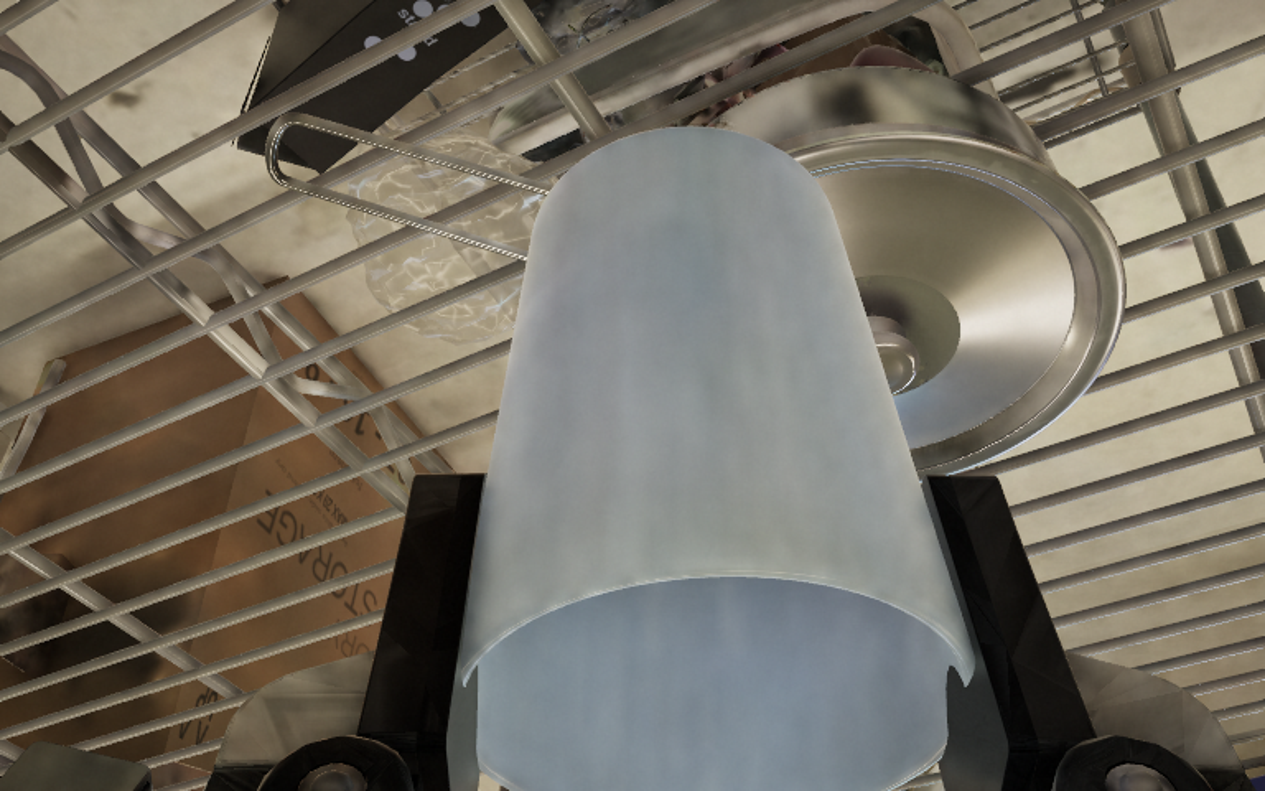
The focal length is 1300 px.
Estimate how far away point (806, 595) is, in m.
0.150
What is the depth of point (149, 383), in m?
1.245
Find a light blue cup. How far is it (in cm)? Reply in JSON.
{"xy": [684, 458], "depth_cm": 11.2}
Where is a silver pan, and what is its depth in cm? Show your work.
Position in the image: (824, 107)
Endpoints: (741, 101), (1026, 123)
Apparent size = sqrt((1026 - 741)**2 + (123 - 101)**2) = 286 px
Real size ~ 5.5 cm
Distance from the camera = focal length * real size / apparent size = 1300 * 5.5 / 286 = 25.0 cm
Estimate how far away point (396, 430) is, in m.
0.373
